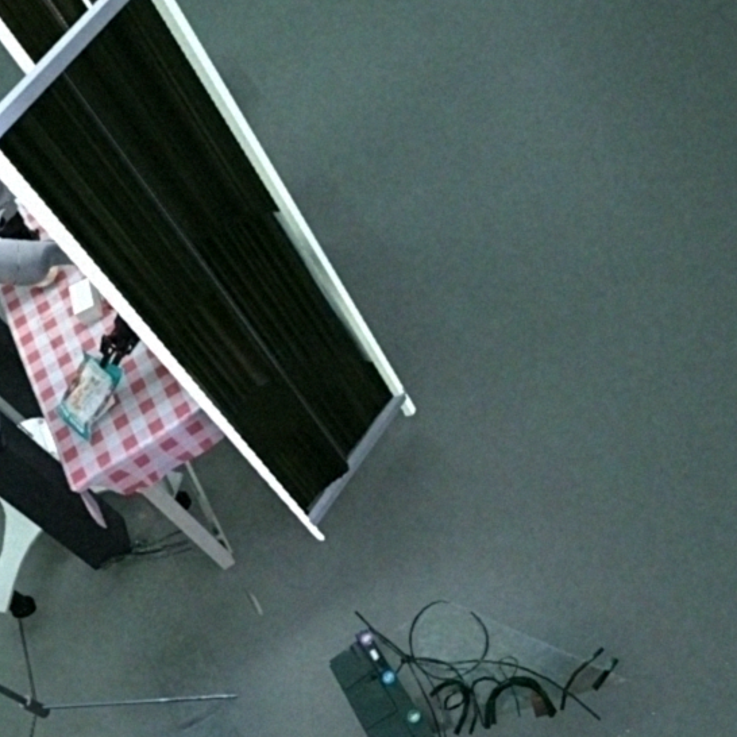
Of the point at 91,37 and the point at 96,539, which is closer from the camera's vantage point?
the point at 91,37

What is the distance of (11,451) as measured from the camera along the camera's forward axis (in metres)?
3.111

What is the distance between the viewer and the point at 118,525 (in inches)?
143.07

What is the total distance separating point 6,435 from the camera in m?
3.125

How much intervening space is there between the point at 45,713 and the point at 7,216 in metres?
1.421

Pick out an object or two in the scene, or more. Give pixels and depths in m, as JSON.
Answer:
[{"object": "white box", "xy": [81, 296], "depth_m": 3.232}]

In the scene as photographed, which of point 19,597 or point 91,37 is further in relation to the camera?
point 19,597

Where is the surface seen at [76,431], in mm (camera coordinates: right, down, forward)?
(-792, 170, 3019)

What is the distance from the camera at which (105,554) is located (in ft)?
11.828

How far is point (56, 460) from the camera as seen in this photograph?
3.397m

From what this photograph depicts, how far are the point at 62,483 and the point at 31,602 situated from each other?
0.513 m

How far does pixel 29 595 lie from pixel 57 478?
1.747ft

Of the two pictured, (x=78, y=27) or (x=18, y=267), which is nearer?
(x=78, y=27)

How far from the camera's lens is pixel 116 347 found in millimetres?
2940

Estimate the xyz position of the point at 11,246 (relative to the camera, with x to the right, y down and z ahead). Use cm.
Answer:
(-85.6, -29.2, 268.5)

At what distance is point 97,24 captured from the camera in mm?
2150

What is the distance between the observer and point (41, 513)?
10.980 ft

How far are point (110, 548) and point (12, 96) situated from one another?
187.4 cm
